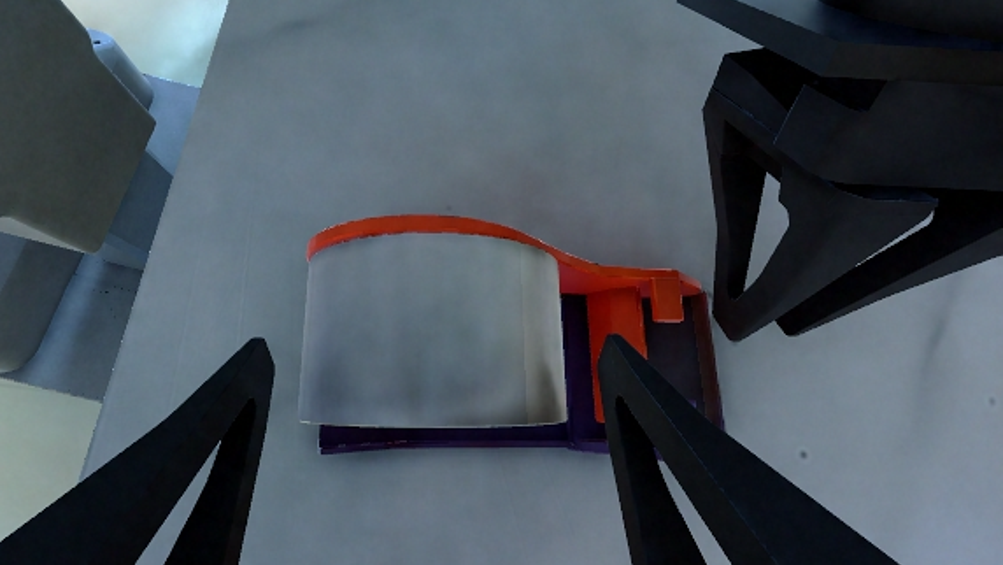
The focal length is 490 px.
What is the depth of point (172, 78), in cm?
107.4
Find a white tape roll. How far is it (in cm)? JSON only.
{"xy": [418, 369], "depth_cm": 12.1}
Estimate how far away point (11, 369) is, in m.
0.658
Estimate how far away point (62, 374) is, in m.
0.668
